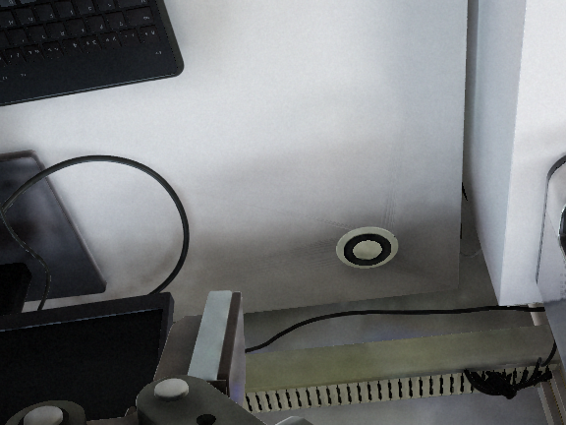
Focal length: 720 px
tool tip to the spot at x=536, y=4 along axis = 40 centimetres.
the spot at x=561, y=8 along-axis offset from fingertips = 41 centimetres.
the spot at x=536, y=4 horizontal offset from tool tip = 15 centimetres to the right.
